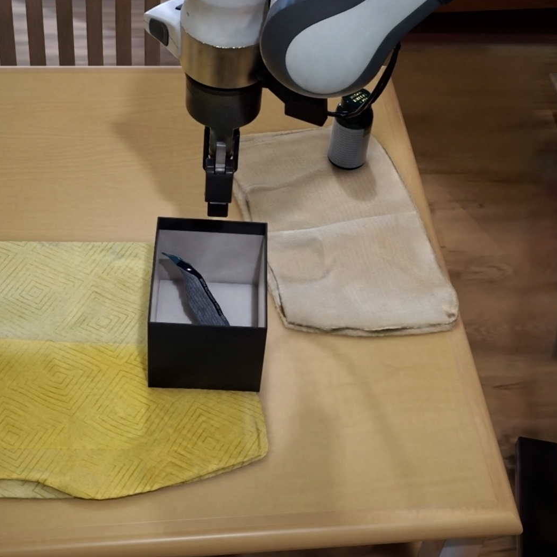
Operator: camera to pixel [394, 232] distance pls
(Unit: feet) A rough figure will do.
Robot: 4 feet
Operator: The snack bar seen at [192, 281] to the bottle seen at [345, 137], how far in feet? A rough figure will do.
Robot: 1 foot
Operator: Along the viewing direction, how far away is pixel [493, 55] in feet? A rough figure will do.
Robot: 10 feet
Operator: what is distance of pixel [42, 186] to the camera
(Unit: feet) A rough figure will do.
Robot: 4 feet
